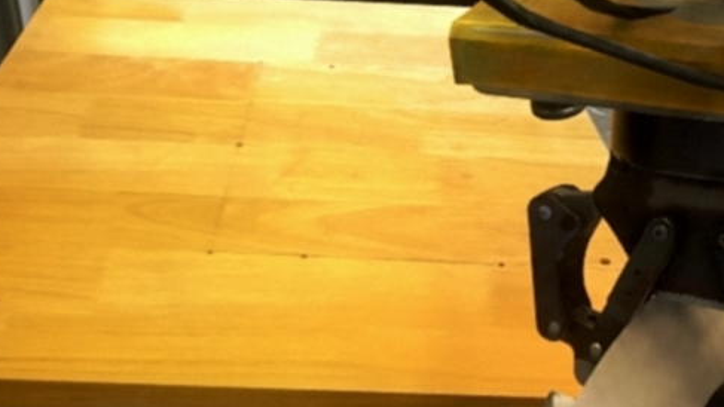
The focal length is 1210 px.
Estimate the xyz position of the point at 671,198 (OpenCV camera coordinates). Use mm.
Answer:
(113, -2, 437)

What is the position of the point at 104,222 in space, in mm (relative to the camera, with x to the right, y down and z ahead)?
(-190, 14, 925)

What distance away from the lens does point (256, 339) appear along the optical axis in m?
0.81

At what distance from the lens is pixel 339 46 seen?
117.8 cm

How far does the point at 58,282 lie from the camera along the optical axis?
0.86m

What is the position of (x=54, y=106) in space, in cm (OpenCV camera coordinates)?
(-26.1, -8.2, 107.1)

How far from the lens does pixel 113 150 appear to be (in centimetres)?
101.1

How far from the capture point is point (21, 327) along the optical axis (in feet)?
2.69

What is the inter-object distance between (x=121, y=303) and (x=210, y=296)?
0.195 feet

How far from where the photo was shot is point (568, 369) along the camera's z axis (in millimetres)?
787

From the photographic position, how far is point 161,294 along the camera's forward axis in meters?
0.85

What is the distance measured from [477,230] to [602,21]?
56.7 cm

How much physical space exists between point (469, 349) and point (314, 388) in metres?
0.11

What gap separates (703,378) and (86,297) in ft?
1.66

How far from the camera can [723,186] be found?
1.397 feet

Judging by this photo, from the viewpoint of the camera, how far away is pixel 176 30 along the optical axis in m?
1.20
